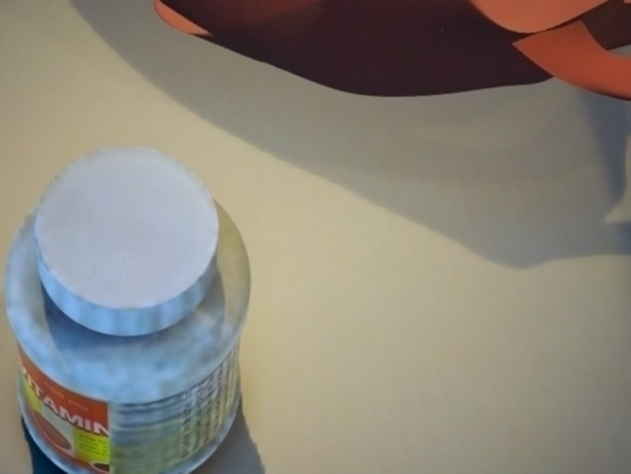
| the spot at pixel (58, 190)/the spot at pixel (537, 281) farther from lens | The spot at pixel (537, 281). |
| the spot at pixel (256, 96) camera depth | 603 mm. |
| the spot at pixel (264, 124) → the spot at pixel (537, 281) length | 85 mm. |
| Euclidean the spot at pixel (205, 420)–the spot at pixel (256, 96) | 110 mm. |
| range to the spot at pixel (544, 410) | 569 mm. |
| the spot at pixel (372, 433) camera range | 563 mm. |
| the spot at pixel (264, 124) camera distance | 600 mm. |
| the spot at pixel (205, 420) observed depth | 530 mm. |
